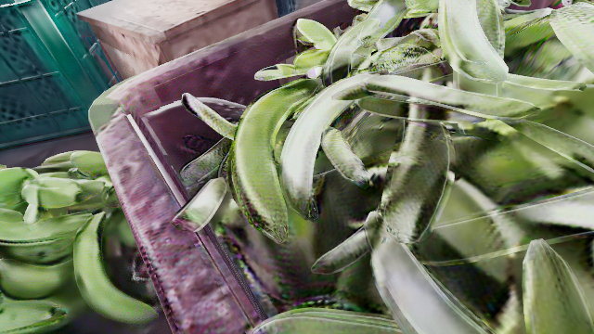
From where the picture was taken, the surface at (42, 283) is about 37.0 cm away.
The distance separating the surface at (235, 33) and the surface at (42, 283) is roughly 43.5 cm.
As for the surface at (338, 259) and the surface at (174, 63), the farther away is the surface at (174, 63).
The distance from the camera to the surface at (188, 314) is 9.4 cm.
